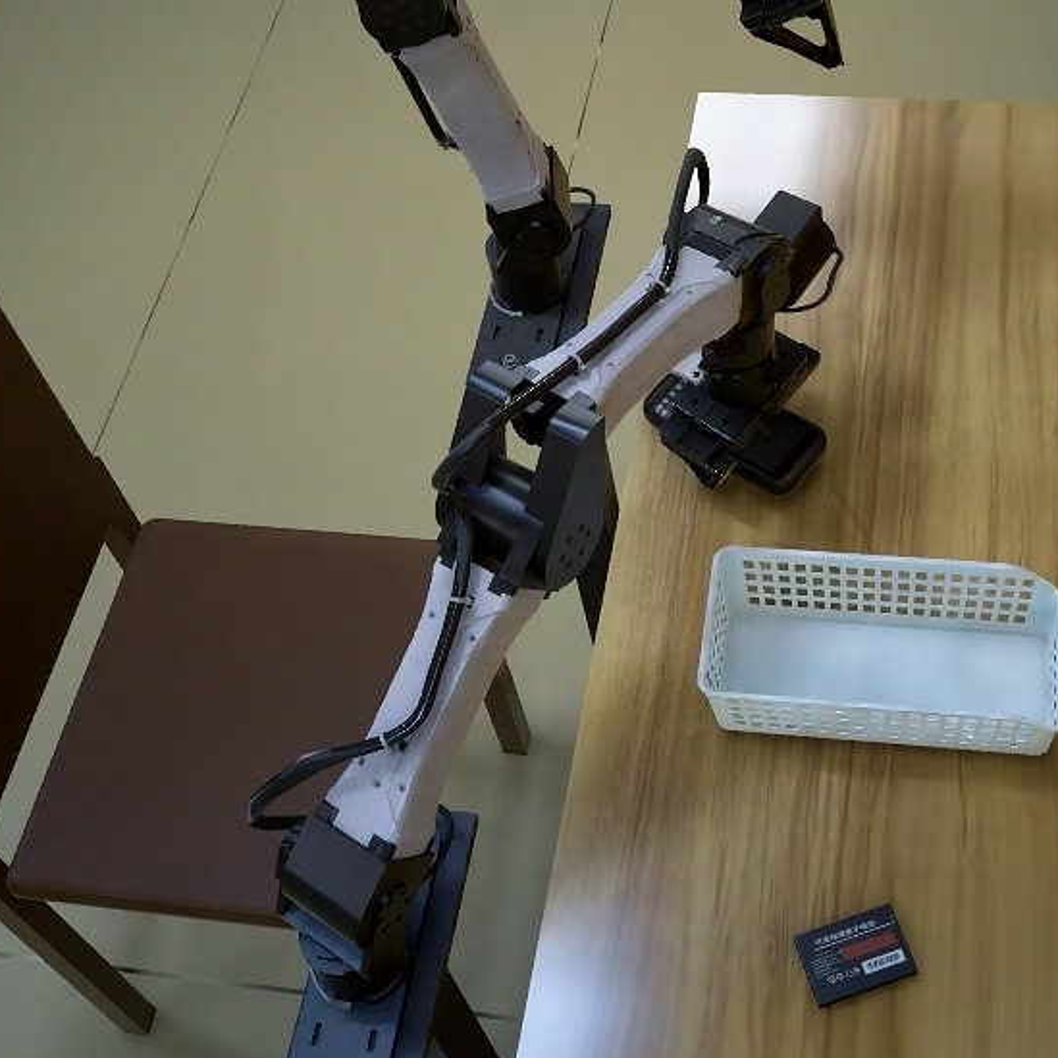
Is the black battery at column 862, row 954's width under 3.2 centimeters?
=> no
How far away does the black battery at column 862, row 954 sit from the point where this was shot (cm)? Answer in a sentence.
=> The range from the camera to the black battery at column 862, row 954 is 115 centimeters.
